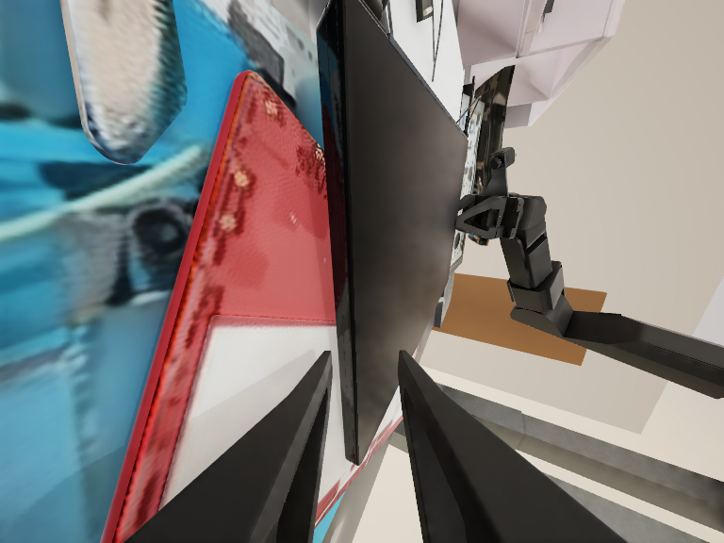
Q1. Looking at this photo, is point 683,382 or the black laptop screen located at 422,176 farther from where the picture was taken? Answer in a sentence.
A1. Out of point 683,382 and the black laptop screen located at 422,176, the one further from the camera is point 683,382.

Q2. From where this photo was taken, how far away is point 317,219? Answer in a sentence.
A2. The distance from the camera to point 317,219 is 9.8 cm.

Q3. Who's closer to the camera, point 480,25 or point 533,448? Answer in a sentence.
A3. Between point 480,25 and point 533,448, the one more in the foreground is point 480,25.

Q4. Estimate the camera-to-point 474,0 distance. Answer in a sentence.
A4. Point 474,0 sits 34.7 cm from the camera.

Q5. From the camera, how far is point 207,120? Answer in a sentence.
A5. Point 207,120 appears at a camera distance of 6.2 cm.

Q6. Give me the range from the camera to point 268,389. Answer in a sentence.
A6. The estimated depth of point 268,389 from the camera is 8.5 cm.

